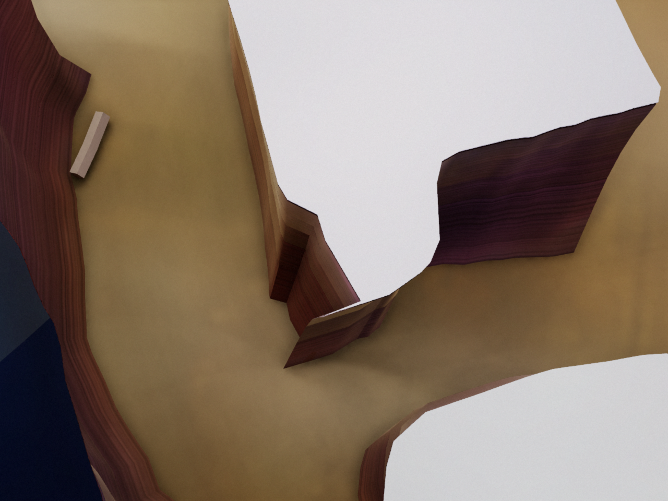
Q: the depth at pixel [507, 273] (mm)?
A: 378
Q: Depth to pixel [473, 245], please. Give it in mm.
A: 368
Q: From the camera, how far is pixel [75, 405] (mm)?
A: 334
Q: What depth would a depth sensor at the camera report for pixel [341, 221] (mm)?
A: 276
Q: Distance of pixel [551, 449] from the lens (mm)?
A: 250
